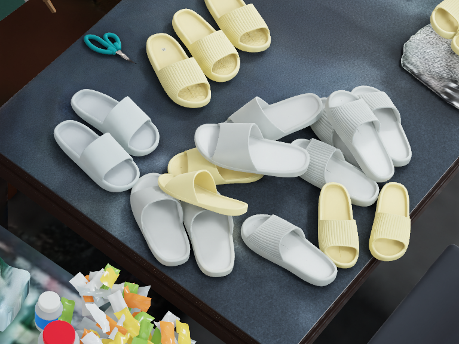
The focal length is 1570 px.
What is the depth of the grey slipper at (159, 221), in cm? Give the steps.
Real span: about 11.0 cm
Endpoints: (141, 230), (182, 210)
Span in pixels = sqrt((182 - 141)^2 + (230 - 210)^2) = 46 px
Depth = focal length * real span / span in pixels = 1570 * 11.0 / 46 = 375.4 cm
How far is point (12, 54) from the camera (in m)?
4.470
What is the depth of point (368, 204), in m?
3.827
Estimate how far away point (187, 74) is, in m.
3.950
